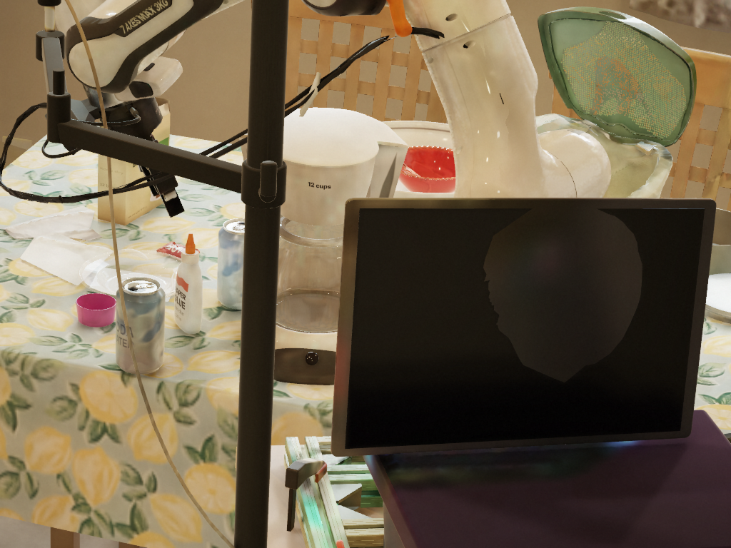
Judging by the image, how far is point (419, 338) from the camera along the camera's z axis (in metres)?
2.19

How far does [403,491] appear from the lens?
216.8 cm

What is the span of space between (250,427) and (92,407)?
2.781ft

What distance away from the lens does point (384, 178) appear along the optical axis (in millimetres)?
3083

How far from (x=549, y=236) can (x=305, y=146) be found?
2.847 ft

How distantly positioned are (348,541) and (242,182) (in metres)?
0.50

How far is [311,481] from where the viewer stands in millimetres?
2609

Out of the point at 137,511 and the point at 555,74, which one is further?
the point at 555,74

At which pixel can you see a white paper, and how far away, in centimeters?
(49, 224), 349.8 centimeters

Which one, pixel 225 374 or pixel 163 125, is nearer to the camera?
pixel 225 374

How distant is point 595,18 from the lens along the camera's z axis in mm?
3271

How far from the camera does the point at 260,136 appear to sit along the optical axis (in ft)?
7.03

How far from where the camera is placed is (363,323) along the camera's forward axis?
2172 millimetres

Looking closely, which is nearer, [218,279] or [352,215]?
[352,215]

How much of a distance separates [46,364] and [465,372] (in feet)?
3.33

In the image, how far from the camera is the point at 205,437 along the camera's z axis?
3044mm

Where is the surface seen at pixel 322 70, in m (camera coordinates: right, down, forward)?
(-0.082, -0.387, 4.240)

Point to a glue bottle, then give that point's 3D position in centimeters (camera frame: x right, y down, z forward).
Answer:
[185, 282], at (-25.4, 1.3, 314.6)

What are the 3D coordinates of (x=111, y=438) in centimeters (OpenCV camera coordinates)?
(-35.1, 22.7, 308.8)
